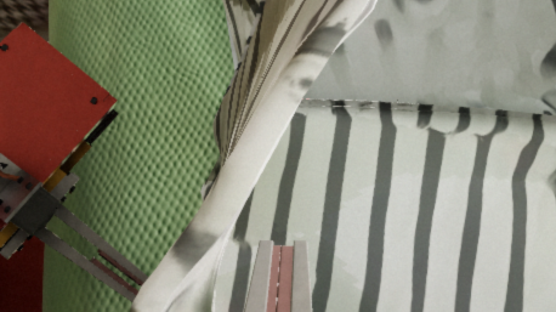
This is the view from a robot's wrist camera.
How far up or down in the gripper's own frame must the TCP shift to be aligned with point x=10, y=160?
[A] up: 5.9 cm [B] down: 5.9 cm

B

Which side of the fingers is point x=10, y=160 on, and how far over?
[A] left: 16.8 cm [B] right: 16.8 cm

A

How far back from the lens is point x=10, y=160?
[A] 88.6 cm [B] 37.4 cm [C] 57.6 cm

B

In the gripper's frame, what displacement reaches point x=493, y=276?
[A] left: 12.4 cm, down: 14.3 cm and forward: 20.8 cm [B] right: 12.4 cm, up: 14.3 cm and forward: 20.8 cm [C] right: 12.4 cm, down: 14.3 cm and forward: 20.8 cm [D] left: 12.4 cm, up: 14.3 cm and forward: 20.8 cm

C

